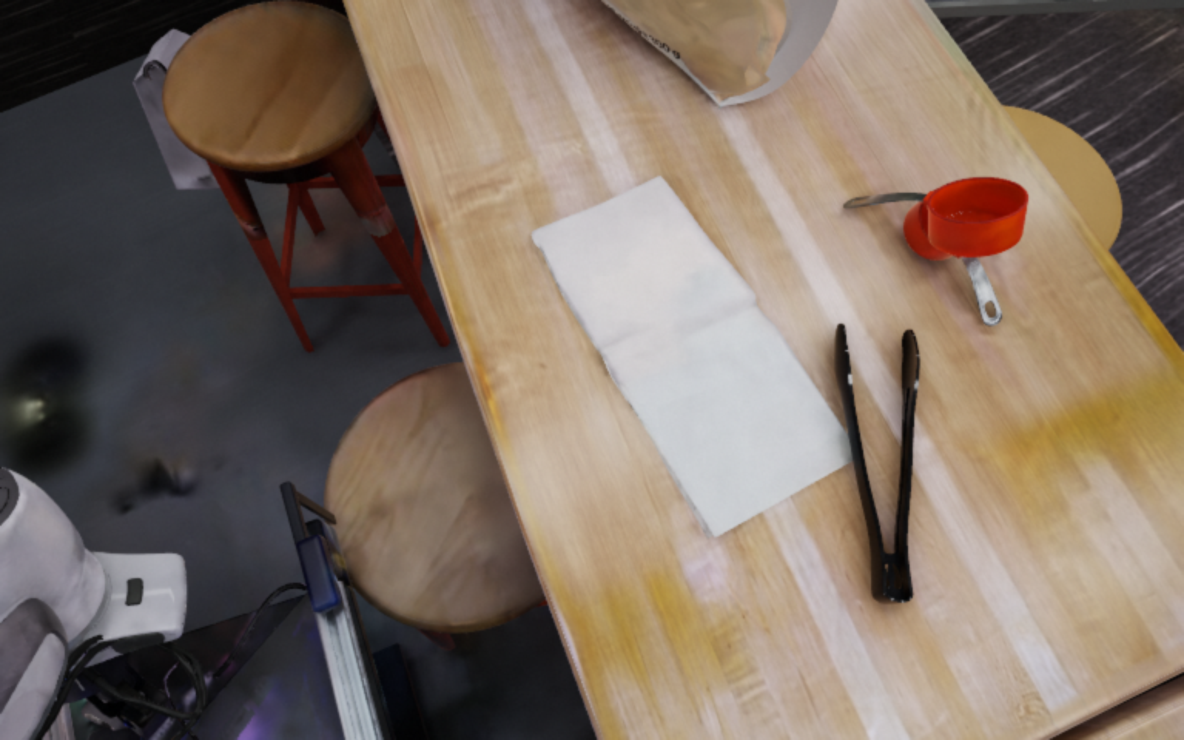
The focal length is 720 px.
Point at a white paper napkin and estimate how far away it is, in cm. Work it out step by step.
Location: (685, 312)
Edges: (606, 200), (784, 498)
Span in the image = sqrt((784 - 606)**2 + (498 - 200)**2) = 347 px
Real span ~ 30.9 cm
Distance from the camera = focal length * real span / span in the image = 720 * 30.9 / 347 = 64.1 cm
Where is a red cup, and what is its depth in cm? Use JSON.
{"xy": [962, 204], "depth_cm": 63.7}
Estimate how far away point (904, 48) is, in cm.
76.2
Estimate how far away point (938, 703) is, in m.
0.521
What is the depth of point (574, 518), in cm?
56.2
